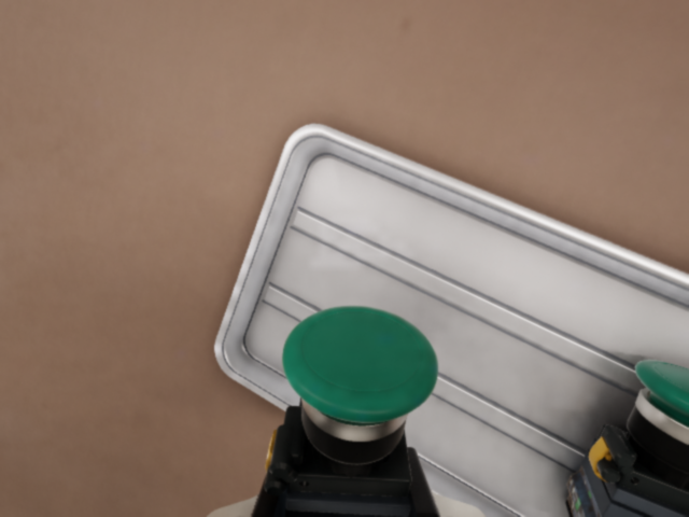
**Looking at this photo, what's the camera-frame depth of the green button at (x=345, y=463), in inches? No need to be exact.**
4in.

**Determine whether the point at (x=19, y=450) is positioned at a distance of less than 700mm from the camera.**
Yes.

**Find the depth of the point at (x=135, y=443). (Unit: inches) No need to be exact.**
10in.

